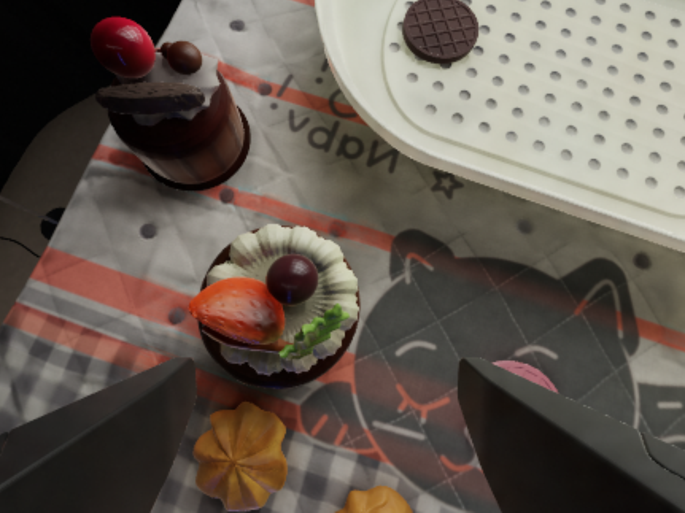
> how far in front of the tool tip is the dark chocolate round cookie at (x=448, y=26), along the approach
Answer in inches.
6.2 in
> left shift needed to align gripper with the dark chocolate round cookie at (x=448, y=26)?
no
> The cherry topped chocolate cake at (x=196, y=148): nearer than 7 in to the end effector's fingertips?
yes
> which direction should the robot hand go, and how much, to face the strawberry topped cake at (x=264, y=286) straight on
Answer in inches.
0.9 in to the left, 0.3 in up
